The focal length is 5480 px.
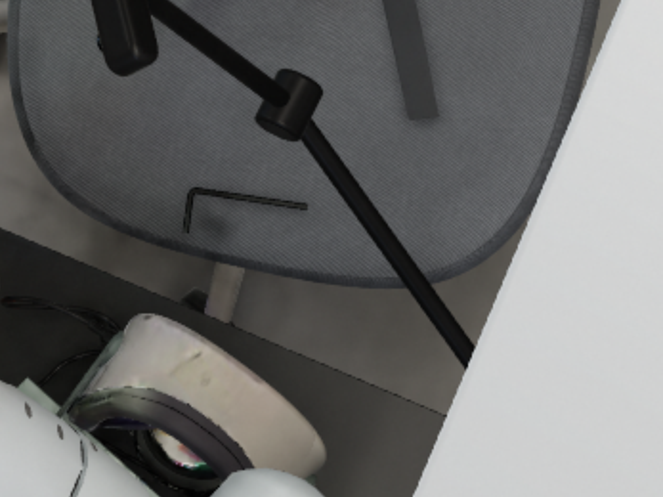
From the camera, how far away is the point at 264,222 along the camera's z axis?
14.716ft

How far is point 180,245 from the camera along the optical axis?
4.493 m

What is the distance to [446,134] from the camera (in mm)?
4493

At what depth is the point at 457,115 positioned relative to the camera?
4495mm

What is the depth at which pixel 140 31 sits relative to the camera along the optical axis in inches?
145.64

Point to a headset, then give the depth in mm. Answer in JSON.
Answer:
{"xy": [184, 387], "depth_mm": 4029}

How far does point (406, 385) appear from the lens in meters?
4.921

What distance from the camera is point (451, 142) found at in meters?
4.492

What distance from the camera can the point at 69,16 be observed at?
4502mm
